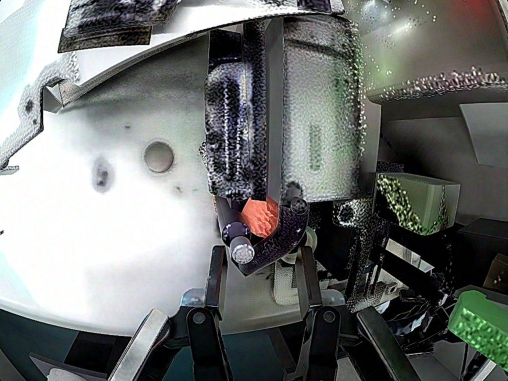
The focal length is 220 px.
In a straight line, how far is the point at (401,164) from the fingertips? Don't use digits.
One hundred eighteen millimetres.

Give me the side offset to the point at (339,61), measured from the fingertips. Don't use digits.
Right: thirty-eight millimetres.

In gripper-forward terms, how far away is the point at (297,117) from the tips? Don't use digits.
Seventeen millimetres.

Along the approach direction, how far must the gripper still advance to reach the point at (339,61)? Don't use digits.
Thirty-seven millimetres.

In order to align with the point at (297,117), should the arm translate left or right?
Right.

